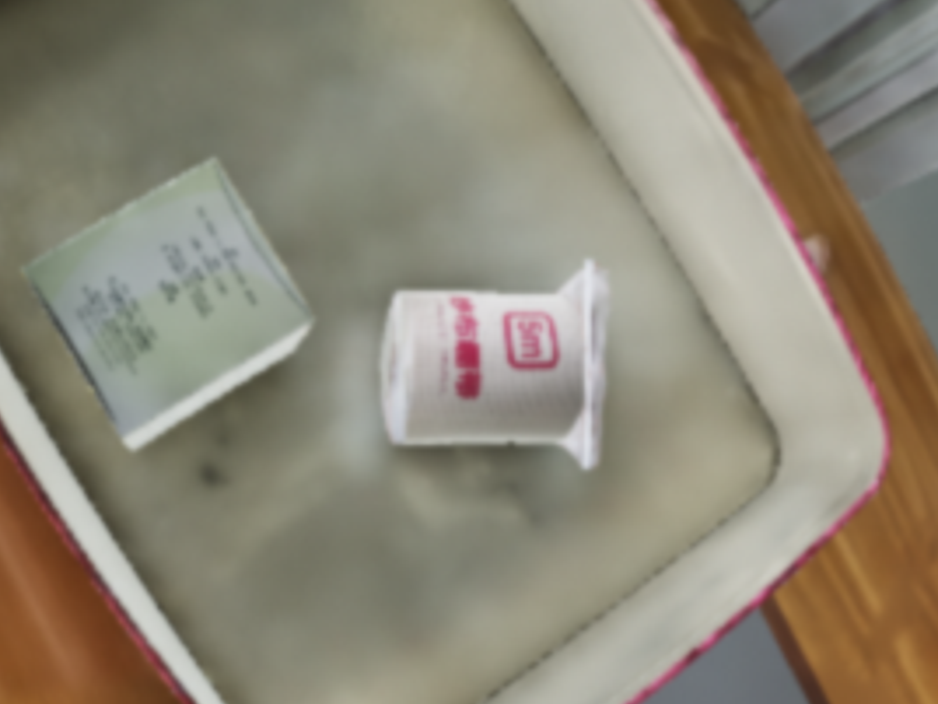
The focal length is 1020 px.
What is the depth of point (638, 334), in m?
0.295
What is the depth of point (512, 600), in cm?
28.0
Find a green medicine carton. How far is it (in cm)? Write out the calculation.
Pixel: (162, 330)
Opposite edges: (73, 362), (266, 241)
Span in pixels = sqrt((266 - 73)**2 + (362 - 241)**2) = 228 px
Physical span ~ 5.1 cm
Distance = focal length * physical span / span in pixels = 1020 * 5.1 / 228 = 22.8 cm
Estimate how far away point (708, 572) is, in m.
0.270
